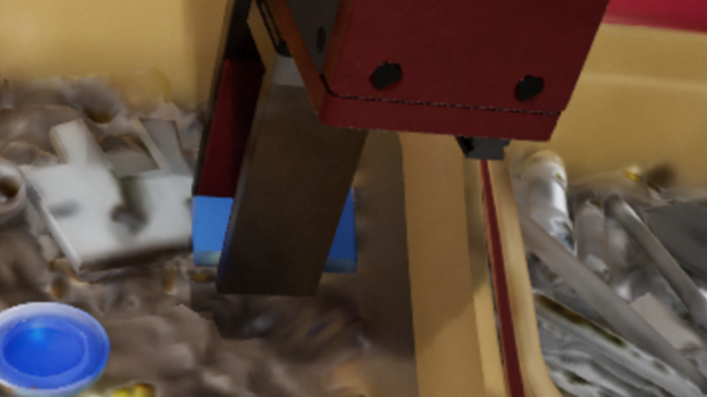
straight-line distance the grey bracket @ 155,222 to the surface at 324,360 (centimetres) = 6.3
lens-to-grey bracket @ 155,222 distance (centimetres) = 33.6
the surface at 514,186 compared to the surface at 324,360, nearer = surface at 324,360
